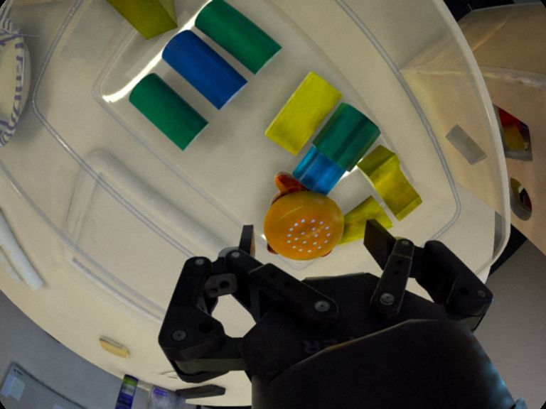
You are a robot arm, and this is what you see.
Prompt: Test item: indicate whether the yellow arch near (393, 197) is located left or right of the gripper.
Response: Right

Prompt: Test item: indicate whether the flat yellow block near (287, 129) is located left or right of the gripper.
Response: Left

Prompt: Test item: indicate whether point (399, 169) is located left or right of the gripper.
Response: Right

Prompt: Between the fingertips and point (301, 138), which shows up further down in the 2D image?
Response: The fingertips

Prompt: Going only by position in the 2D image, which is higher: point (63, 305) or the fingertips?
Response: The fingertips

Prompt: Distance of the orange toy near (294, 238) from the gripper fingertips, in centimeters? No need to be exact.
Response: 2 centimeters

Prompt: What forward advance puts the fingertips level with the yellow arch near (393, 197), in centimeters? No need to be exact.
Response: 2 centimeters

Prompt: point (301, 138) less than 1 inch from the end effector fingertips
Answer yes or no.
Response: No

